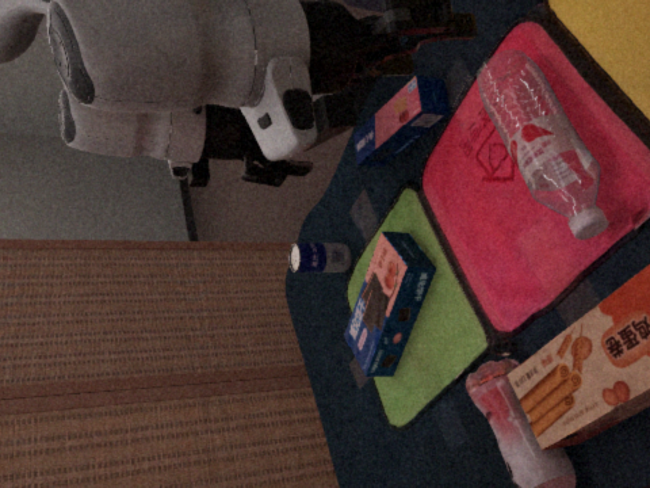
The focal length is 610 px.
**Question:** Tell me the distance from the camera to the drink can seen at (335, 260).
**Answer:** 43.1 inches.

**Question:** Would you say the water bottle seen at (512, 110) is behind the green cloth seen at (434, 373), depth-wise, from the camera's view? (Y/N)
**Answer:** N.

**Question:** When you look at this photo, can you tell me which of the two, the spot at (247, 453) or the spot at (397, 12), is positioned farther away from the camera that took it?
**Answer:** The spot at (247, 453).

